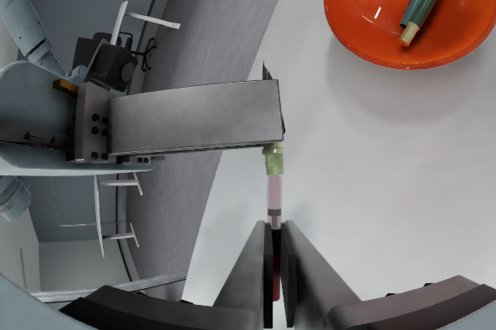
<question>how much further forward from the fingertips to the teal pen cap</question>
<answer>0.7 inches.</answer>
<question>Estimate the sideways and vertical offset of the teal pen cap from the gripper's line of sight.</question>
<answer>4.4 inches right, 6.4 inches up.</answer>
